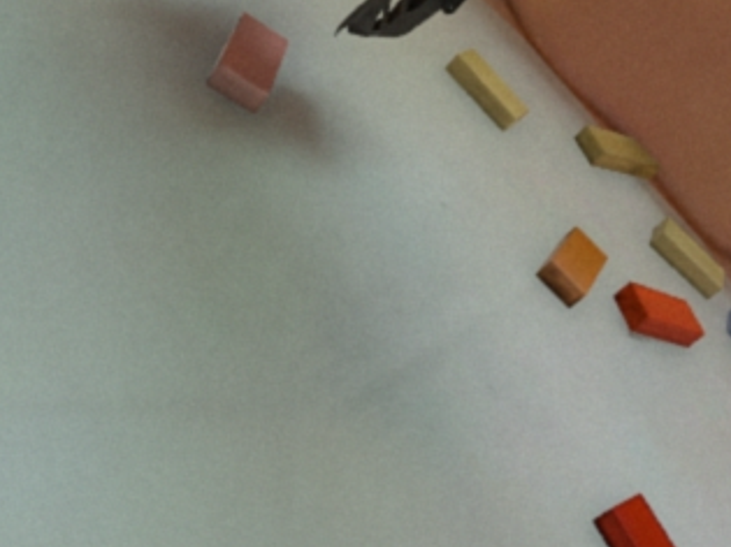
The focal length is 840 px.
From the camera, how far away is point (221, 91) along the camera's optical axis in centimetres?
40.4

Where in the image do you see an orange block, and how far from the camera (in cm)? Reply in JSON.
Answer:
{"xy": [569, 265], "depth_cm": 47.3}

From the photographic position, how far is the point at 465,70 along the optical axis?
22.02 inches

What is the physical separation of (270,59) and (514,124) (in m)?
0.210

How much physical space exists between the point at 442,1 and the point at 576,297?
0.182 metres

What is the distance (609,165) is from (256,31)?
0.308 m

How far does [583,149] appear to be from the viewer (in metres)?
0.620

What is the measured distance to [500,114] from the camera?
22.00 inches

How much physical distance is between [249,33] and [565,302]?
0.732 feet

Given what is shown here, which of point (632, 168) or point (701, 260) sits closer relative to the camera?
point (701, 260)

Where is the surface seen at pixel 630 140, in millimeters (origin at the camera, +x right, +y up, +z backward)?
(205, 103, -649)

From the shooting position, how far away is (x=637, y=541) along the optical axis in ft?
1.182

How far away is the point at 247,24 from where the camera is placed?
42.9cm

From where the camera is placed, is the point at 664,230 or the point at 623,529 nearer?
the point at 623,529

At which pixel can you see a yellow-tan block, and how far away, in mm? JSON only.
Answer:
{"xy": [592, 142], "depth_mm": 614}

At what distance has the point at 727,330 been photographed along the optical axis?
1.885ft

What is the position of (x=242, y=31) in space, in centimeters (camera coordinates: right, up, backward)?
(-6.1, 12.1, -42.3)

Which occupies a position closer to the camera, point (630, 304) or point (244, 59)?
point (244, 59)

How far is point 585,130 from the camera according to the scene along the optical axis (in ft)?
2.033
